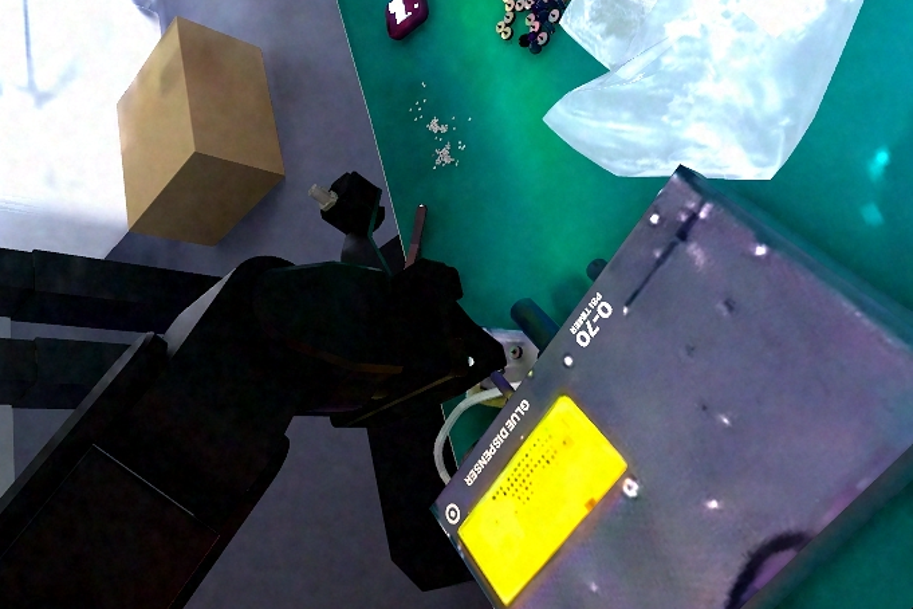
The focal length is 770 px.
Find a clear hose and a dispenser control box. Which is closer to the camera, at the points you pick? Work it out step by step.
Clear hose: at (449, 424), depth ≈ 51.5 cm
Dispenser control box: at (774, 357), depth ≈ 31.5 cm
Comparison: 31.5 < 51.5
Closer to the camera: dispenser control box
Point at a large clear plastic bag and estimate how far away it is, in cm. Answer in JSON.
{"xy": [759, 51], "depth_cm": 36.0}
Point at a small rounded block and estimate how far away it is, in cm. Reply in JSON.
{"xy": [414, 15], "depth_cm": 59.1}
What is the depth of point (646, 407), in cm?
35.5
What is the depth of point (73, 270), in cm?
77.6
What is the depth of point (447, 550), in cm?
122.8
